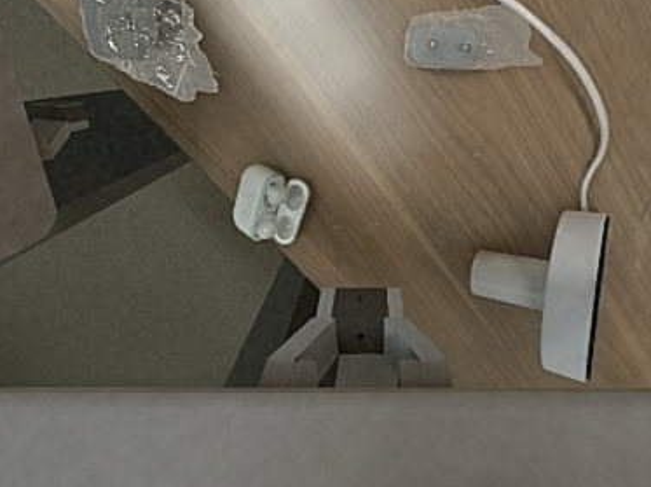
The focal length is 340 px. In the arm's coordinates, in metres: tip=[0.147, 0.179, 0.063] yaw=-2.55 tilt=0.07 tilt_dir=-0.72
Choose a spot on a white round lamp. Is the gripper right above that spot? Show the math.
White round lamp: pixel (550, 292)
Going straight down, the gripper lands at: (372, 170)
Error right in the picture ≈ 0.112 m
Error up in the picture ≈ -0.048 m
Picture right, in the arm's axes = (cos(yaw), sin(yaw)) = (cos(-2.55), sin(-2.55)) = (-0.830, -0.558)
Picture up, in the arm's axes = (-sin(yaw), cos(yaw)) = (0.558, -0.830)
Move = error right × picture right + error up × picture up = 0.112 × (-0.830, -0.558) + (-0.048) × (0.558, -0.830) = (-0.120, -0.023) m
New position = tip + move = (0.147, 0.179) + (-0.120, -0.023) = (0.027, 0.156) m
Length of the move = √((-0.120)² + (-0.023)²) = 0.122 m
Lined up (within 0.02 m)? 0.122 ≥ 0.02, so no
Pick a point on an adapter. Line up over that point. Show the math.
Adapter: pixel (433, 35)
Going straight down, the gripper lands at: (372, 170)
Error right in the picture ≈ 0.035 m
Error up in the picture ≈ 0.096 m
Picture right, in the arm's axes = (cos(yaw), sin(yaw)) = (cos(-2.55), sin(-2.55)) = (-0.830, -0.558)
Picture up, in the arm's axes = (-sin(yaw), cos(yaw)) = (0.558, -0.830)
Move = error right × picture right + error up × picture up = 0.035 × (-0.830, -0.558) + 0.096 × (0.558, -0.830) = (0.025, -0.099) m
New position = tip + move = (0.147, 0.179) + (0.025, -0.099) = (0.172, 0.080) m
Length of the move = √(0.025² + (-0.099)²) = 0.102 m
Lined up before moving (within 0.02 m)? 0.102 ≥ 0.02, so no
